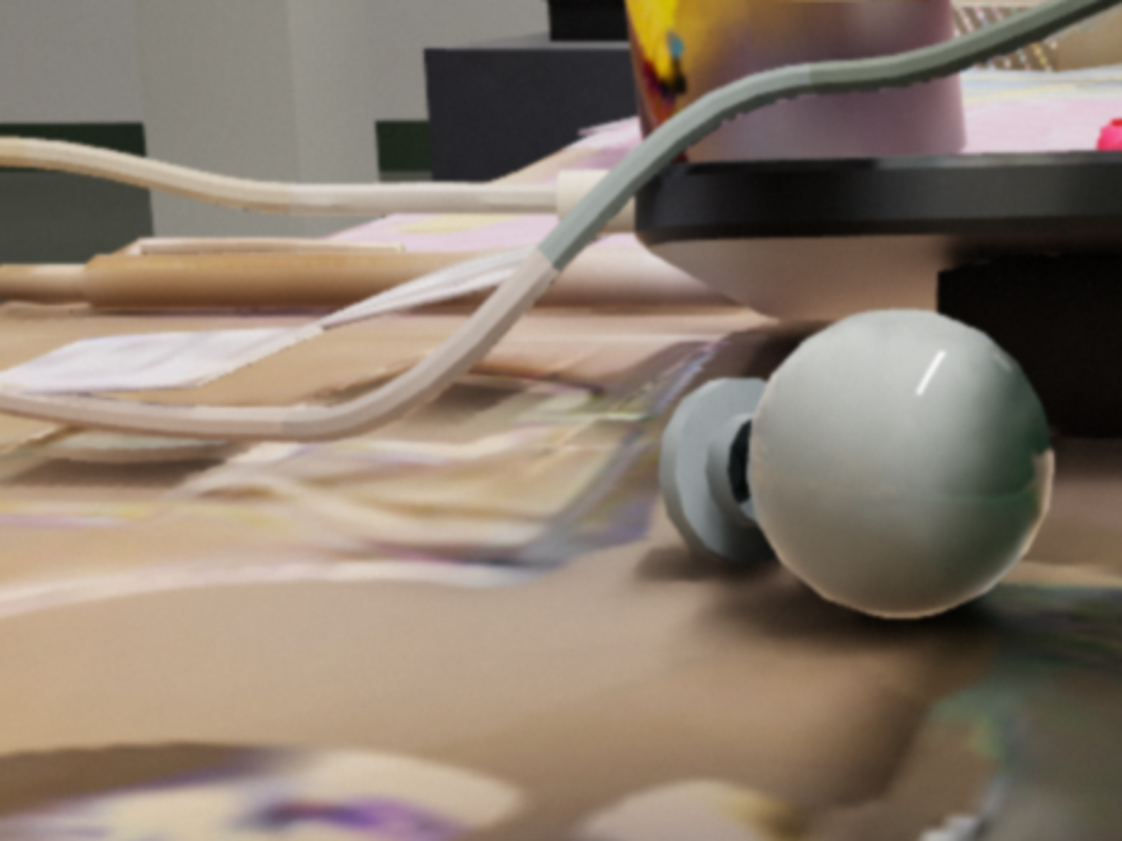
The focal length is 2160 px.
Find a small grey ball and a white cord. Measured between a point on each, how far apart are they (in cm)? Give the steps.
Small grey ball: at (909, 495), depth ≈ 17.6 cm
White cord: at (102, 367), depth ≈ 25.1 cm
Difference across the image ≈ 8.9 cm
Depth difference = 25.1 - 17.6 = 7.5 cm
Straight-line distance = √(difference across the image² + depth difference²) = √(8.9² + 7.5²) = 11.6 cm
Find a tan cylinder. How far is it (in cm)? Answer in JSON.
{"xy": [187, 279], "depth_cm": 34.2}
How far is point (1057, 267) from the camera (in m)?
0.241
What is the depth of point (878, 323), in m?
0.184
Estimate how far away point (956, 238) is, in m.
0.233
